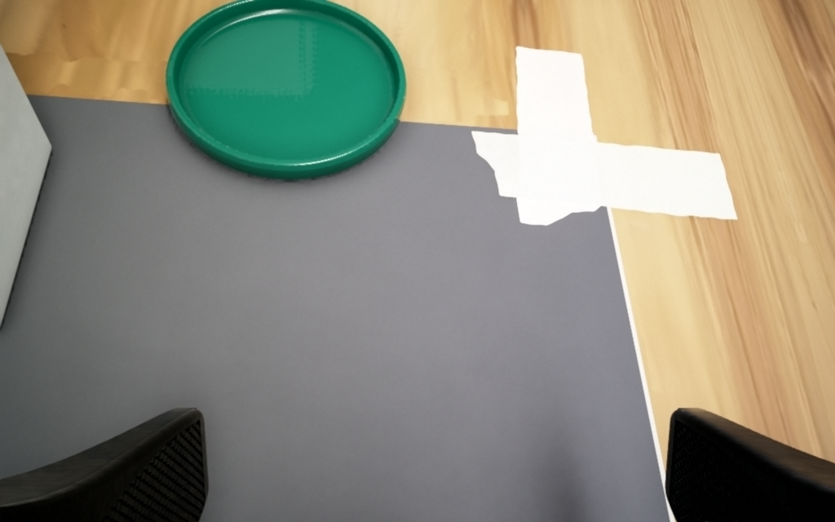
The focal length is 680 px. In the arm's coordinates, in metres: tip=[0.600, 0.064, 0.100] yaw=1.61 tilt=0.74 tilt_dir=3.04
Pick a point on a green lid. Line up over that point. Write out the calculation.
Green lid: at (351, 95)
Spot straight below the gripper: (412, 498)
Gap right in the image ≈ -0.023 m
Gap up in the image ≈ 0.143 m
Image right, in the arm's axes = (cos(yaw), sin(yaw)) = (cos(1.61), sin(1.61)) = (-0.039, 0.999)
Image up, in the arm's axes = (-sin(yaw), cos(yaw)) = (-0.999, -0.039)
Move = gap right × image right + gap up × image up = -0.023 × (-0.039, 0.999) + 0.143 × (-0.999, -0.039) = (-0.142, -0.029) m
New position = tip + move = (0.600, 0.064) + (-0.142, -0.029) = (0.458, 0.035) m
Distance to move = √((-0.142)² + (-0.029)²) = 0.145 m
Lined up before the move (within 0.02 m)? 0.145 ≥ 0.02, so no
